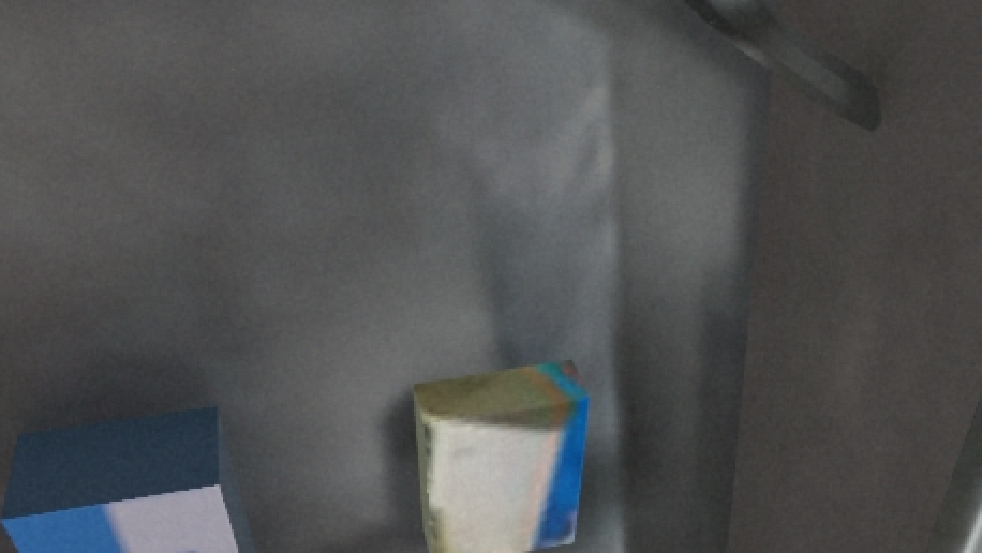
Q: Say the depth of the small white block.
A: 19.7 centimetres
Q: For a two-finger grasp, how wide is the small white block?
A: 3.6 centimetres
